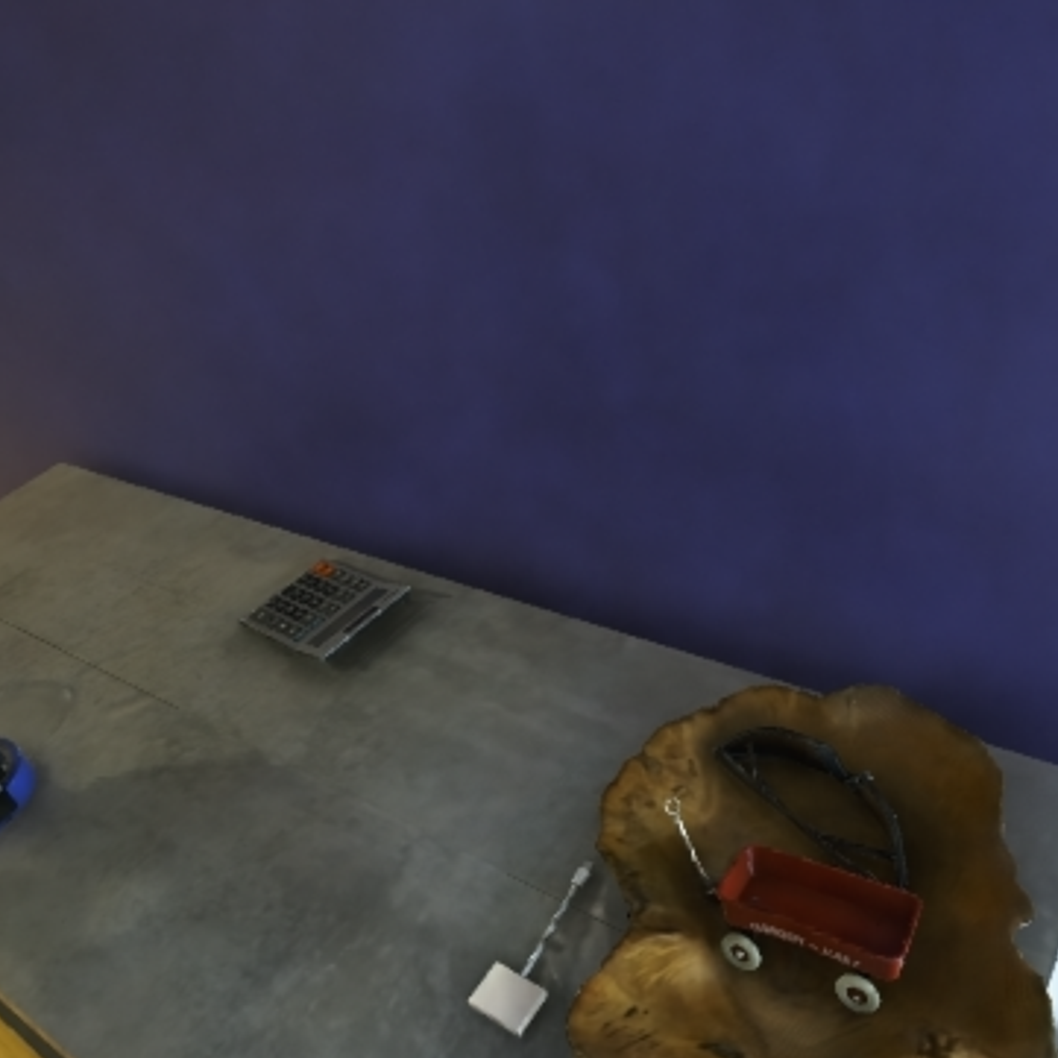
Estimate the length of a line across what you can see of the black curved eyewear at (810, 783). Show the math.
Physical span ≈ 11.7 cm
Endpoints: (748, 730), (905, 864)
Span in the image = sqrt((905 - 748)^2 + (864 - 730)^2) = 206 px
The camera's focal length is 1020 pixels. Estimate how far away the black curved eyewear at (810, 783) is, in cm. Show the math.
Depth = focal length * physical span / span in the image = 1020 * 11.7 / 206 = 57.9 cm
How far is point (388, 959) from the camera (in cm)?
62.1
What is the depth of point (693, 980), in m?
0.539
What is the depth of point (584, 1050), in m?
0.504
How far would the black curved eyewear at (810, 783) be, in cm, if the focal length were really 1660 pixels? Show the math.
Depth = focal length * physical span / span in the image = 1660 * 11.7 / 206 = 94.3 cm
